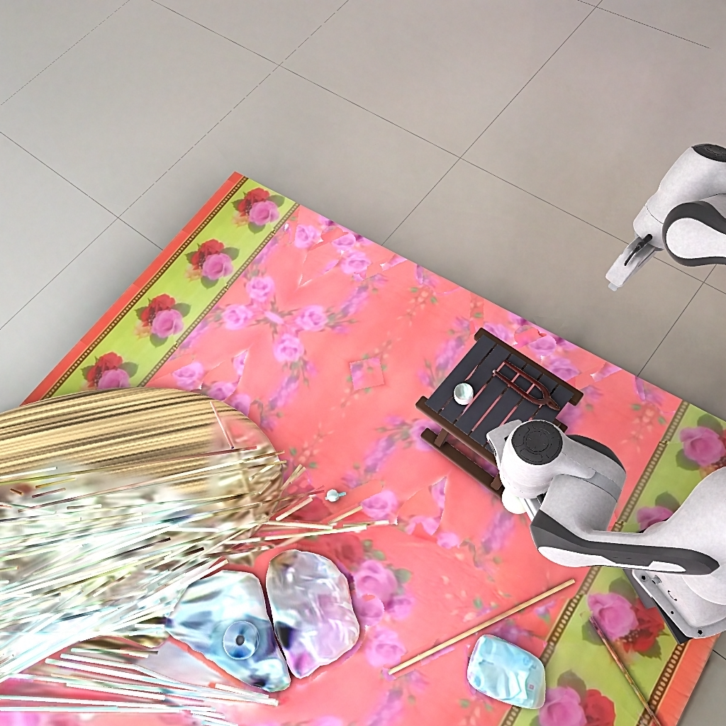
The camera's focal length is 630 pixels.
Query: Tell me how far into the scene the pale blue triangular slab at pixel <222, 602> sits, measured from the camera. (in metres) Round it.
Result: 1.5 m.
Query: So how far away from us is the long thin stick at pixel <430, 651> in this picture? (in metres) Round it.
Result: 1.4 m.
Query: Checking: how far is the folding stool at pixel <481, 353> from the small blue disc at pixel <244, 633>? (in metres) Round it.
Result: 0.8 m.
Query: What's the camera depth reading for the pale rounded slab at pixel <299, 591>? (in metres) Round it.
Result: 1.5 m.
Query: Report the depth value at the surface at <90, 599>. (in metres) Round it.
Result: 1.5 m.
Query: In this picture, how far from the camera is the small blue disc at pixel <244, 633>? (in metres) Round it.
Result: 1.4 m.
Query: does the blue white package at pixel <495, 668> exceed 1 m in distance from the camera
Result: Yes.
